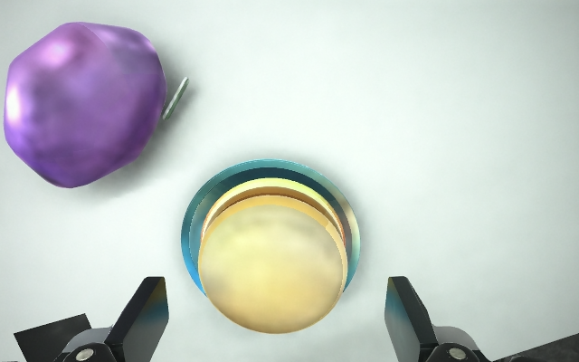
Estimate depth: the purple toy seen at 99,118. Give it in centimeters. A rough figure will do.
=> I'd say 16 centimeters.
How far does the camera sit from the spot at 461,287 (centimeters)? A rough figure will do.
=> Estimated at 23 centimeters.
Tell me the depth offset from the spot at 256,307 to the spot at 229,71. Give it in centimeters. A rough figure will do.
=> By about 5 centimeters.
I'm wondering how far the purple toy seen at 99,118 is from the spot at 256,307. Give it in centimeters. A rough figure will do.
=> About 11 centimeters, straight-line.
